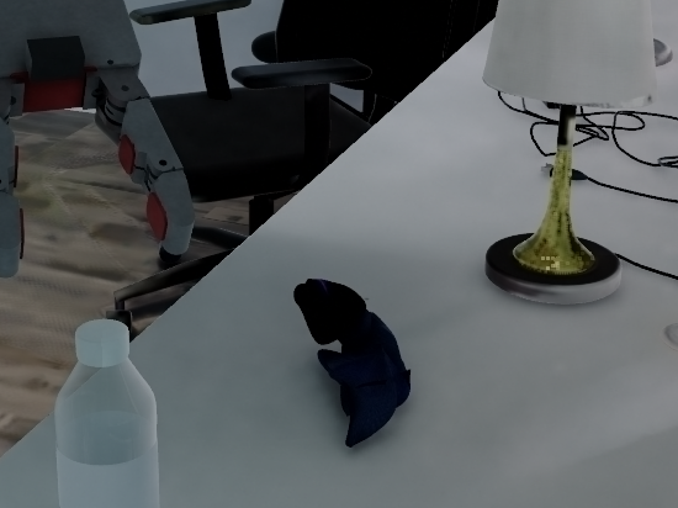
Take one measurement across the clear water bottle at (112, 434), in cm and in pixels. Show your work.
Physical size ≈ 6.0 cm
Edges: (55, 437), (157, 433)
Size in the image = sqrt((157 - 55)^2 + (437 - 433)^2) = 102 px
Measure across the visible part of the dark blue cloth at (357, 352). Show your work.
Physical size ≈ 6.7 cm
Edges: (321, 365), (395, 339)
Size in the image = sqrt((395 - 321)^2 + (365 - 339)^2) = 78 px
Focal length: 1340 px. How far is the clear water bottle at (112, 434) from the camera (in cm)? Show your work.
Distance from the camera = focal length * physical size / size in the image = 1340 * 6.0 / 102 = 78.8 cm
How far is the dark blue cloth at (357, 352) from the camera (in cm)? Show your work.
Distance from the camera = focal length * physical size / size in the image = 1340 * 6.7 / 78 = 115.1 cm
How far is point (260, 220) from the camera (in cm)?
286.7
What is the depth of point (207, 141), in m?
2.754
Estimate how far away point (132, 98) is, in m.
1.023
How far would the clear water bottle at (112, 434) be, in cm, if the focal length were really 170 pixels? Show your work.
Distance from the camera = focal length * physical size / size in the image = 170 * 6.0 / 102 = 10.0 cm
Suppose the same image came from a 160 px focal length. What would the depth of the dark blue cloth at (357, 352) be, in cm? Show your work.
Distance from the camera = focal length * physical size / size in the image = 160 * 6.7 / 78 = 13.7 cm
